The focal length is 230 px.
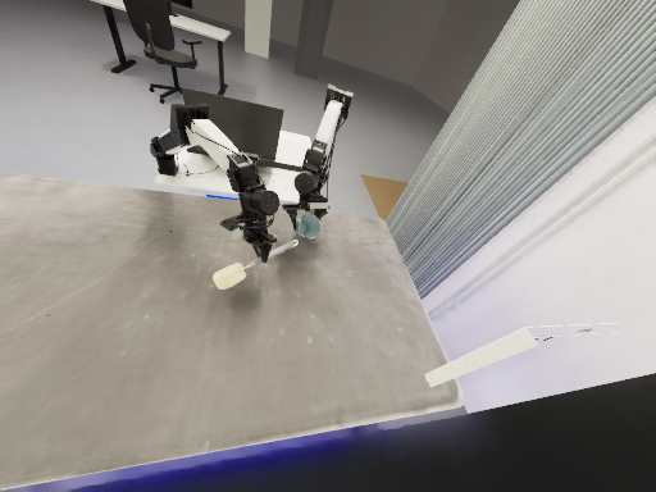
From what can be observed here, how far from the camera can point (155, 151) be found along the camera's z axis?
31.82 inches

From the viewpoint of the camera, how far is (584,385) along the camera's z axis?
0.88m

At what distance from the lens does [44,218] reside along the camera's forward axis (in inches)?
25.57

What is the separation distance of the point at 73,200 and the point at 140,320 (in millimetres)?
507

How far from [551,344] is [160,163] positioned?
1.77 meters

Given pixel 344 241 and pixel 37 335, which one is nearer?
pixel 37 335

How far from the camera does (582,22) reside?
0.95m

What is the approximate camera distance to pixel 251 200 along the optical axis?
546 mm

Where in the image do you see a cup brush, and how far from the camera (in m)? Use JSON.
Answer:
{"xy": [233, 274], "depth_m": 0.599}

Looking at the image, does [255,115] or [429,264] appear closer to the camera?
[255,115]

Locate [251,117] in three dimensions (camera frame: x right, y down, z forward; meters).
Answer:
(-0.306, -0.517, 0.913)

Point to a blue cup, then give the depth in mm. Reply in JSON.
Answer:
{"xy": [305, 228], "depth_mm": 878}

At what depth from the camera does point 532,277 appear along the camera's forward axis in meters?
1.08

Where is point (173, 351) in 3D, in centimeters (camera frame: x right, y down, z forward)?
(-35.3, 24.2, 52.0)

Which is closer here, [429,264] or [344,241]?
[344,241]

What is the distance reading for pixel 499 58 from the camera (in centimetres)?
128.5

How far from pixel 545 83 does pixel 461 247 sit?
874 millimetres

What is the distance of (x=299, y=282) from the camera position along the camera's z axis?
73.7cm

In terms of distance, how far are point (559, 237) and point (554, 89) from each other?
677 millimetres
